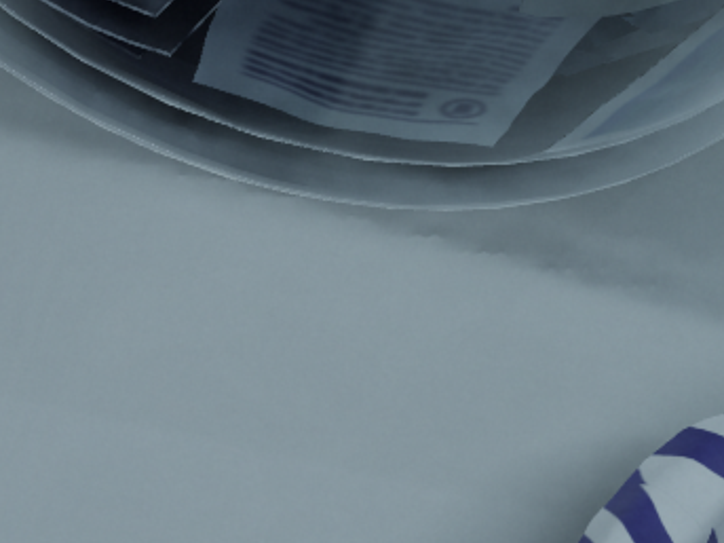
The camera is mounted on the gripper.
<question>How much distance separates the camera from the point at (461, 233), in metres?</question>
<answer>0.255</answer>
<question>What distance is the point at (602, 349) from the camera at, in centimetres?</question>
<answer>25.5</answer>
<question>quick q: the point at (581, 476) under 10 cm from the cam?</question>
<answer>no</answer>
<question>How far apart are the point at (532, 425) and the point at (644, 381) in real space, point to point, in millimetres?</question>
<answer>22</answer>
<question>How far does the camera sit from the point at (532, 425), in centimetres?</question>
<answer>24.7</answer>
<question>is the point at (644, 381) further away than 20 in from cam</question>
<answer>no</answer>
